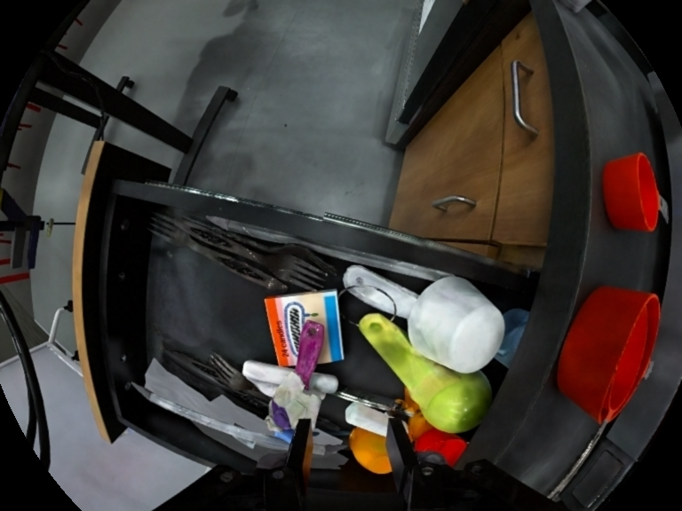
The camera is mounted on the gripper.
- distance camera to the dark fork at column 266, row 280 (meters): 0.23
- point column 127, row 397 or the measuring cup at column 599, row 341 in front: measuring cup at column 599, row 341
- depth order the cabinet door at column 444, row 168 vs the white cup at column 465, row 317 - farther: cabinet door
